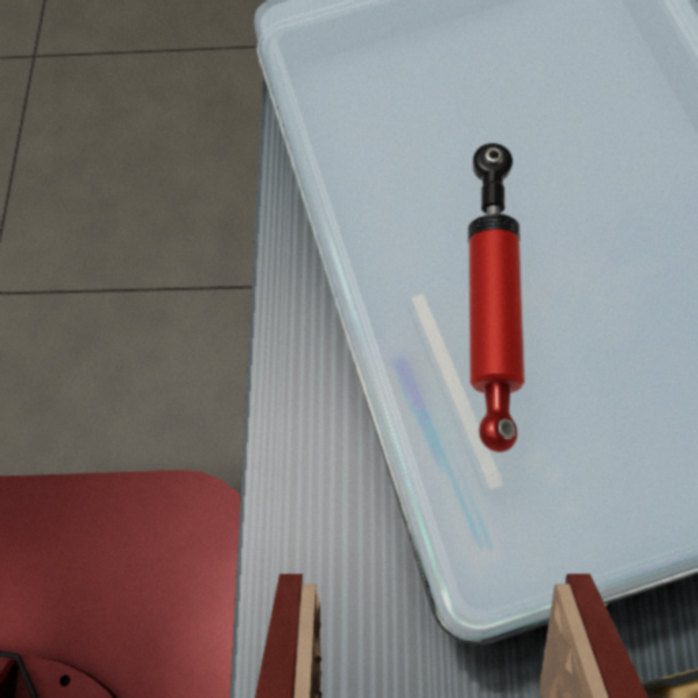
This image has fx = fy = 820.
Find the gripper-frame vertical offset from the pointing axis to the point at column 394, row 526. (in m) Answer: In the end effector's frame, the vertical correction needed to align with the point at column 394, row 526 is 0.037 meters down.
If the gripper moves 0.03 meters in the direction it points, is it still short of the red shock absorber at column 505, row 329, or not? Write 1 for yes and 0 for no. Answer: 1
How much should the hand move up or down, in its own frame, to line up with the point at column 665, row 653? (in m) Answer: For the arm to point straight at the point at column 665, row 653, its up/down shift in the gripper's frame is 0.054 meters down.
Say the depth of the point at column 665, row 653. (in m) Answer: Somewhere near 0.194 meters.
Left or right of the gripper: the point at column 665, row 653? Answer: right
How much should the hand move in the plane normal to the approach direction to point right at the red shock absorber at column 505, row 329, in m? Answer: Just 0.019 meters to the right and 0.025 meters up.
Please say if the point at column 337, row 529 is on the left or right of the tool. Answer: Left, no doubt.
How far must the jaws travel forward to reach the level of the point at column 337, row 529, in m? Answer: Roughly 0.074 meters ahead of the tips.
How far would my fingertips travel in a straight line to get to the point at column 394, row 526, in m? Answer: About 0.082 meters.
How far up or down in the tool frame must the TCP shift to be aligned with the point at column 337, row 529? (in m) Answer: For the arm to point straight at the point at column 337, row 529, its up/down shift in the gripper frame is 0.038 meters down.
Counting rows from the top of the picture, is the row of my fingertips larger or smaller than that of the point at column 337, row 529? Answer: The row number is larger for the fingertips.
